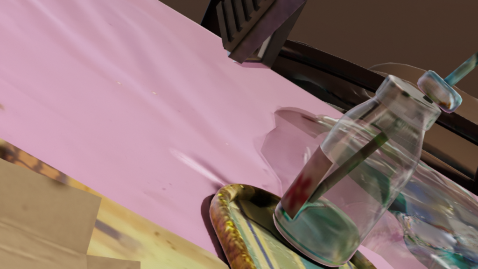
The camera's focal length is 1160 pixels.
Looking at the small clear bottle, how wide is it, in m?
0.046m
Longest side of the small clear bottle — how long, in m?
0.100m
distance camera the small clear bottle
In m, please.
0.569m
